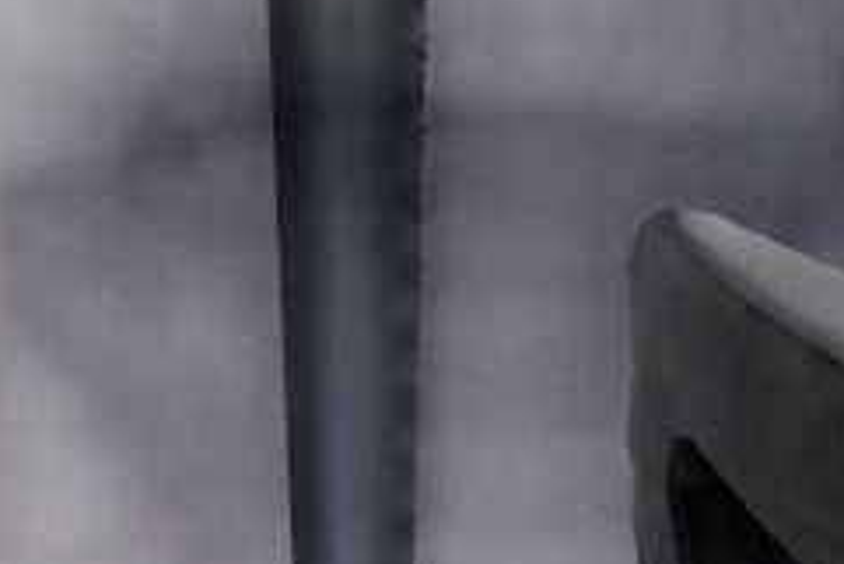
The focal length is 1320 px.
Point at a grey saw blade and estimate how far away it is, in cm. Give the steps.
Pixel: (351, 159)
Endpoints: (276, 224), (420, 224)
Size in pixels = 420 − 276 = 144 px
True size ≈ 1.0 cm
Depth = focal length × true size / size in pixels = 1320 × 1.0 / 144 = 9.2 cm
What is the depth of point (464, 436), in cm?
10.6
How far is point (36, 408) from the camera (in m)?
0.105
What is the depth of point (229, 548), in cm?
11.3
